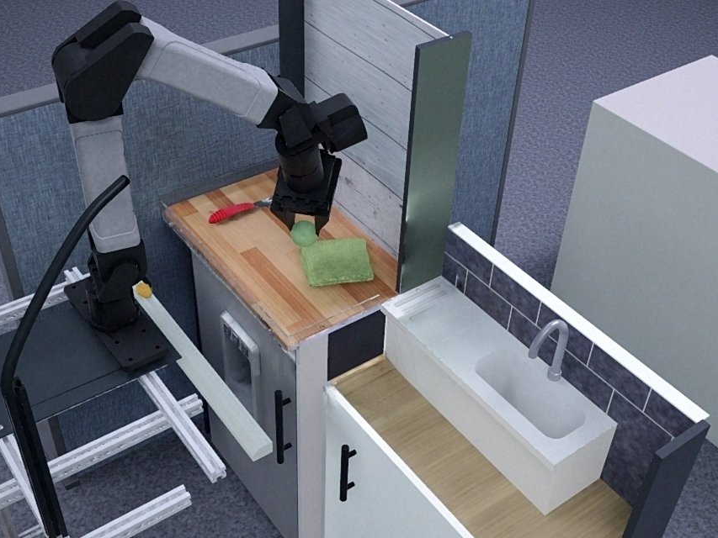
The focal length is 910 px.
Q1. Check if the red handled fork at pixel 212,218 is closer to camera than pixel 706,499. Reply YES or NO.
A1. YES

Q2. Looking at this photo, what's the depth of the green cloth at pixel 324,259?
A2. The camera is 1.44 meters from the green cloth at pixel 324,259.

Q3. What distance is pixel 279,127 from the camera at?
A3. Pixel 279,127 sits about 1.16 meters away.

